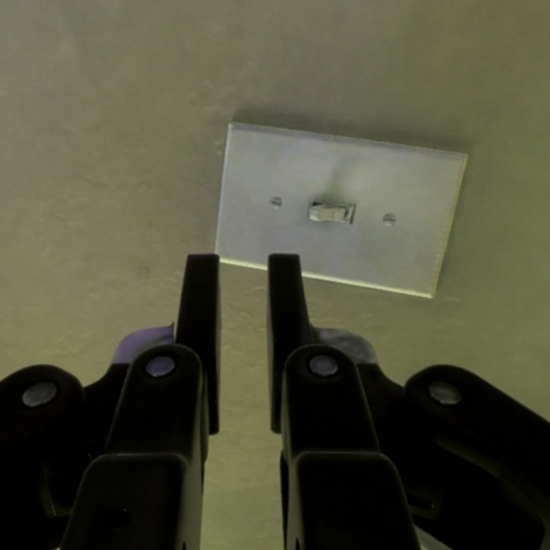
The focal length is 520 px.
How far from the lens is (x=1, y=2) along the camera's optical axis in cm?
27.2

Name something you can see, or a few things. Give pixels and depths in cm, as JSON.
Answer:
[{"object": "light switch", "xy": [386, 187], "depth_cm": 27.7}]

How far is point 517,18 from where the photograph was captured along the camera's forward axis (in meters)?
0.246

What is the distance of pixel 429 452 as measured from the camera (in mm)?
81

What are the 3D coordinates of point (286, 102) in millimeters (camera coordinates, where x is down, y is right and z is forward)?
(-91, 6, 272)

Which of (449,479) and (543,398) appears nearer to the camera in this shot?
(449,479)

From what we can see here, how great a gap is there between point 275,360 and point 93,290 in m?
0.255

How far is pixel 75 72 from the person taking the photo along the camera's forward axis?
0.280 m

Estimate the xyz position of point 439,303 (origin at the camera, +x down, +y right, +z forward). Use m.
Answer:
(0.015, 0.091, 0.298)

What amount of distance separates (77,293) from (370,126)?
204 mm

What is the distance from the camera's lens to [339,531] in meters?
0.058

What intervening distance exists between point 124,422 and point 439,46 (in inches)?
9.68

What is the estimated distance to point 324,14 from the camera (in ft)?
0.837

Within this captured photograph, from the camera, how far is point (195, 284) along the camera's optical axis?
0.367 feet

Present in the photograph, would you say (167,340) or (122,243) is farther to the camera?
(122,243)

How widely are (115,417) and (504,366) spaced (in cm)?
27.7

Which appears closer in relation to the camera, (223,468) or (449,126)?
(449,126)

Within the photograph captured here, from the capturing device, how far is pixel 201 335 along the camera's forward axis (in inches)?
3.79
